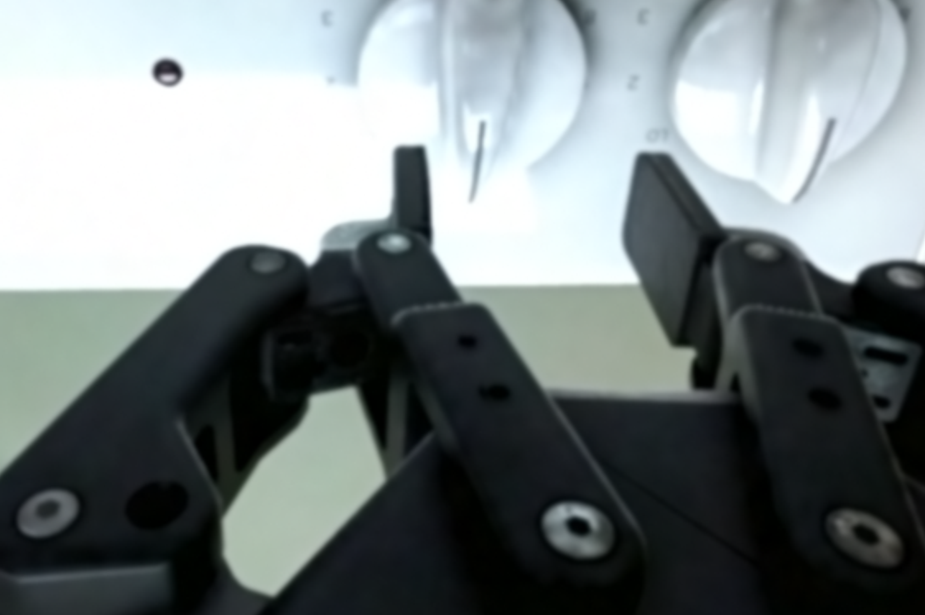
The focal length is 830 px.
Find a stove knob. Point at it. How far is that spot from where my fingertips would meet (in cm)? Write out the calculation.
Where the fingertips would meet: pixel (522, 190), depth ≈ 17.0 cm
Stove knob: pixel (507, 73), depth ≈ 16.7 cm
Forward = object depth − fingertip depth = 16.7 − 17.0 = -0.3 cm
Right of the fingertips ≈ -0.3 cm
Down from the fingertips ≈ -2.4 cm
Total distance = √(forward² + right² + down²) = √((-0.3)² + (-0.3)² + (-2.4)²) = 2.4 cm
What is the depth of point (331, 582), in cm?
7.4
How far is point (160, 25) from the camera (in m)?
0.188
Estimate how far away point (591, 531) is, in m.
0.070
